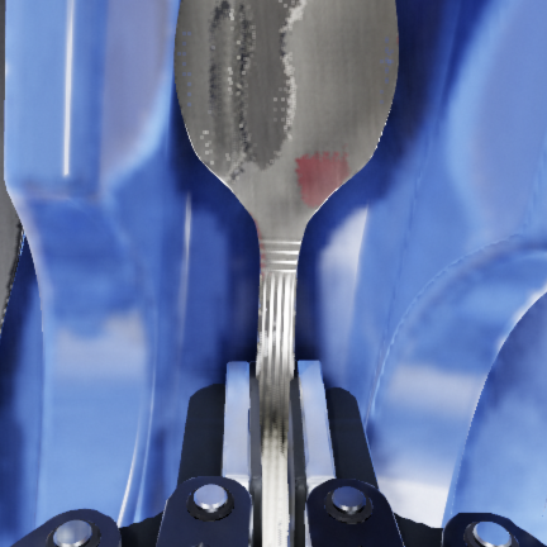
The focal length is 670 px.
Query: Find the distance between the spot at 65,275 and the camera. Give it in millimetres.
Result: around 112 mm
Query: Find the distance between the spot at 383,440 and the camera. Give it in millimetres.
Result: around 146 mm
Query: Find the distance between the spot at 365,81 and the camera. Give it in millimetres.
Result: around 116 mm
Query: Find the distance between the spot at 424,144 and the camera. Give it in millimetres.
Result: around 120 mm
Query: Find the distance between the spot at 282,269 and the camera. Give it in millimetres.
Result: around 125 mm
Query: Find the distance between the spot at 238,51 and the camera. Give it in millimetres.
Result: around 115 mm
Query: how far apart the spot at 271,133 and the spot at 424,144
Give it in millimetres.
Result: around 28 mm
